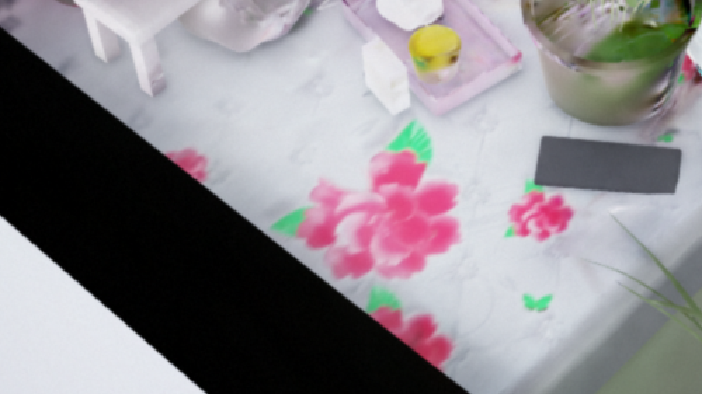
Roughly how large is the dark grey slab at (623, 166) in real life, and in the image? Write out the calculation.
True span ≈ 16.6 cm
Edge pixels: (537, 160), (679, 171)
Apparent span = √((679 - 537)² + (171 - 160)²) = 142 px
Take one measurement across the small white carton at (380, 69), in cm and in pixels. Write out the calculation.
True span ≈ 8.9 cm
Edge pixels: (362, 48), (409, 103)
Apparent span = √((409 - 362)² + (103 - 48)²) = 72 px
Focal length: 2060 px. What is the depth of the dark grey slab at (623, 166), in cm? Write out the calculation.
Distance = focal length · true span / apparent span = 2060 · 16.6 / 142 = 240.8 cm
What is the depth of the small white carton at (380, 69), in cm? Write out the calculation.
Distance = focal length · true span / apparent span = 2060 · 8.9 / 72 = 254.6 cm
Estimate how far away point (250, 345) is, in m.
2.817
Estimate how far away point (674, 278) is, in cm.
229.6
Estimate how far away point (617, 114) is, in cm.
241.9
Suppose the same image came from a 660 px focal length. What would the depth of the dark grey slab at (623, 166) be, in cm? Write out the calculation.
Distance = focal length · true span / apparent span = 660 · 16.6 / 142 = 77.2 cm
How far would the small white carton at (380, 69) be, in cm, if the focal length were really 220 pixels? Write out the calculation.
Distance = focal length · true span / apparent span = 220 · 8.9 / 72 = 27.2 cm
